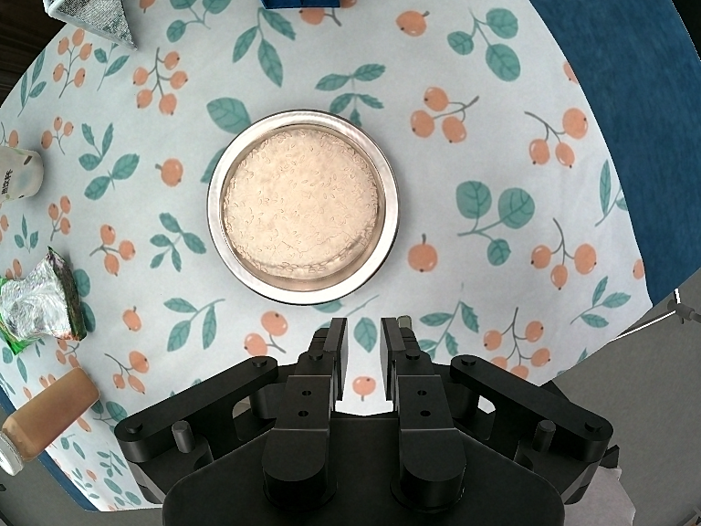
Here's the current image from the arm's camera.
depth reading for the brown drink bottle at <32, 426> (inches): 8.2
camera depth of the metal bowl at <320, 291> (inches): 9.5
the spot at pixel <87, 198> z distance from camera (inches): 10.6
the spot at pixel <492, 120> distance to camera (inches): 9.7
